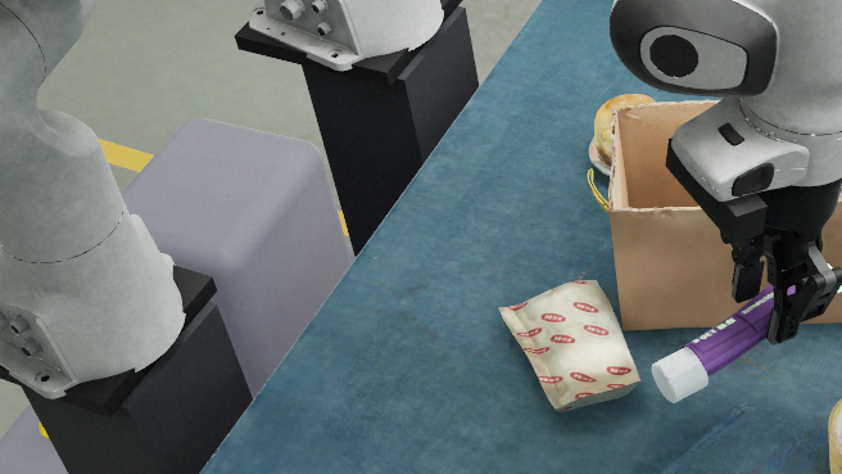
**Could you estimate how far the red patterned snack bag seen at (x=578, y=317) is from the camera? (Unit: feet)**
4.6 feet.

**How wide should I open the fingers to get around the red patterned snack bag seen at (x=578, y=317)? (Unit: feet)**
0.3 feet.

